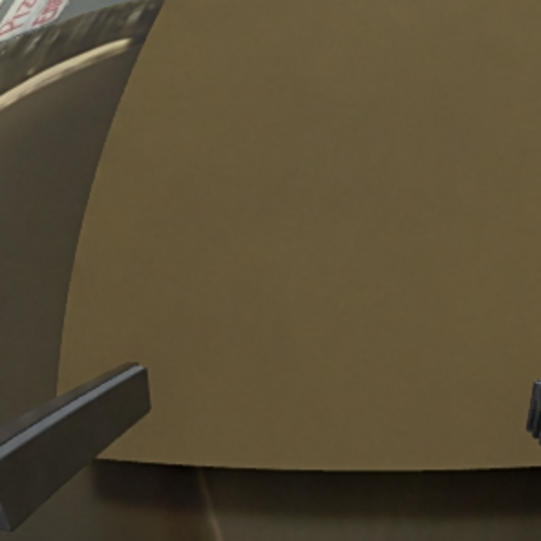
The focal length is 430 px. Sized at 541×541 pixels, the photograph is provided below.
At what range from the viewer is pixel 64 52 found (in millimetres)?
269

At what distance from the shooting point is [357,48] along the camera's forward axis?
0.180 meters

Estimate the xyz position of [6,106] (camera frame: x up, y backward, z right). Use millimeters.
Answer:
(133, -267, -198)

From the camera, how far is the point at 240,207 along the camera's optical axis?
0.168 meters

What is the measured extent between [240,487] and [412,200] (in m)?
0.138

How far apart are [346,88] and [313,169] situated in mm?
43

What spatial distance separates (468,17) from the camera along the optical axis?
17.7 centimetres

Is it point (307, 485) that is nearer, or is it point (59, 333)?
point (307, 485)

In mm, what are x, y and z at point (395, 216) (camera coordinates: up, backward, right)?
(21, -155, 46)

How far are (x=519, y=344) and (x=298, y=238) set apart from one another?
9.1 centimetres

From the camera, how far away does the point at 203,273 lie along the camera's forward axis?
16.4cm

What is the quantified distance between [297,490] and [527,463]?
96 mm

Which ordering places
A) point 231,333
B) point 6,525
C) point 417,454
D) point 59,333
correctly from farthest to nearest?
point 59,333, point 231,333, point 417,454, point 6,525

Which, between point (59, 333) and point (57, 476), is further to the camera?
point (59, 333)

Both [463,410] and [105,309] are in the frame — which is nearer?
[463,410]

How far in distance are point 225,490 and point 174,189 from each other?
0.427 ft

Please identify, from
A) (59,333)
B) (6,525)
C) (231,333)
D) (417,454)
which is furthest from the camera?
(59,333)

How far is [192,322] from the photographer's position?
16.0 centimetres

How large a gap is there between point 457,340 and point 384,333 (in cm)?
2.7

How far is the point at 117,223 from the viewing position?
178 millimetres

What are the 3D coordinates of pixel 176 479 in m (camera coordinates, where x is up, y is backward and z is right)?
(-0.091, -0.173, -0.046)

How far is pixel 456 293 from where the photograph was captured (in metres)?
0.144

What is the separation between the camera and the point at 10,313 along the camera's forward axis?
0.707 feet
